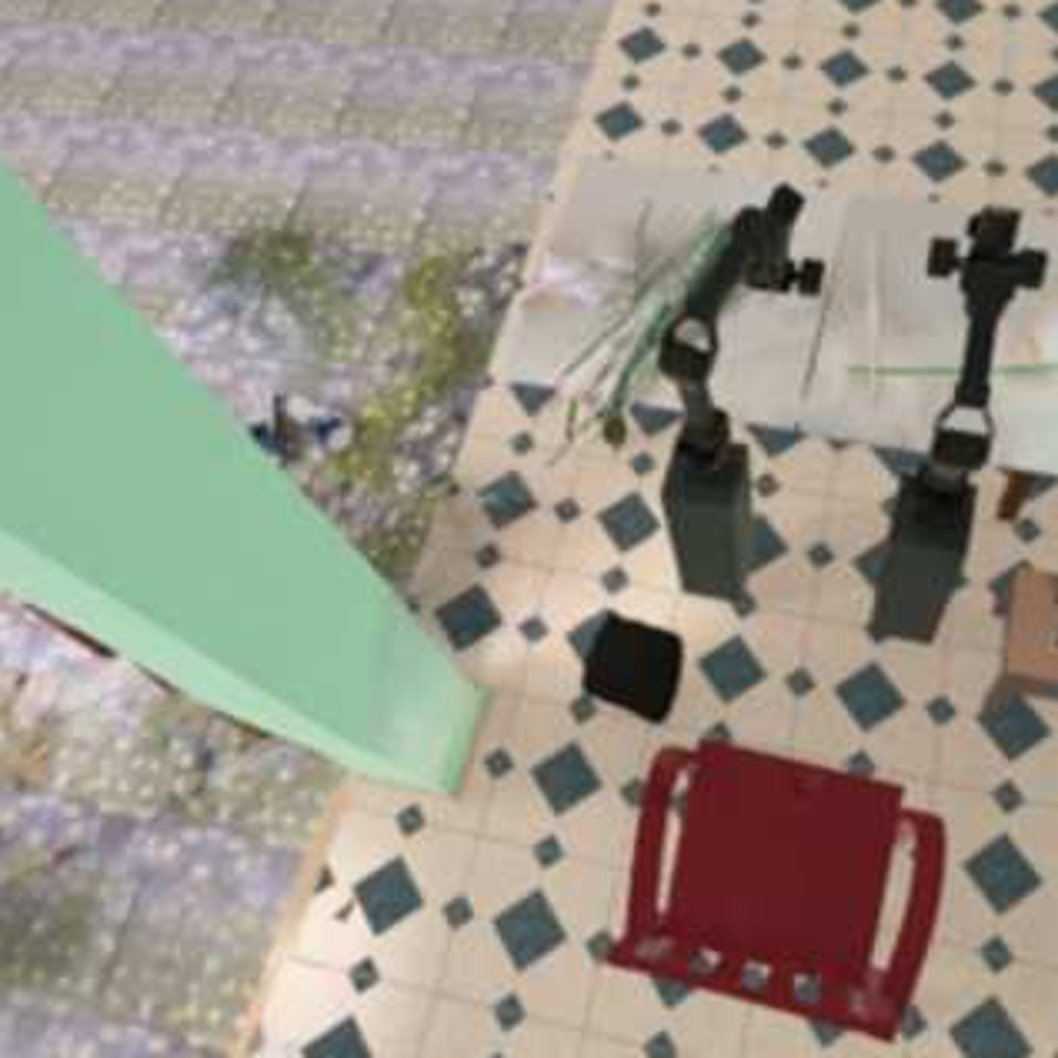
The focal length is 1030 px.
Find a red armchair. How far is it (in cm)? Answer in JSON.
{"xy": [739, 856], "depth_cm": 186.6}
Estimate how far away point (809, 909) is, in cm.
182.1
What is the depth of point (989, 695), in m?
2.165
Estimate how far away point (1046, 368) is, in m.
1.954
